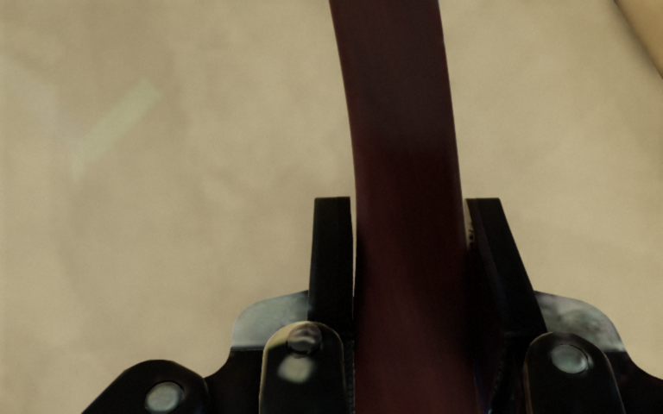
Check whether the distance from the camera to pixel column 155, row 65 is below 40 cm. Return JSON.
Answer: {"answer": true}
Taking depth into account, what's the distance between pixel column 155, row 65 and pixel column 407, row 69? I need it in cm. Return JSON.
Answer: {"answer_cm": 10.1}
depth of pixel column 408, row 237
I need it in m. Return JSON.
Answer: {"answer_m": 0.118}
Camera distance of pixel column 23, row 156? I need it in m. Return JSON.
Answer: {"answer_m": 0.189}
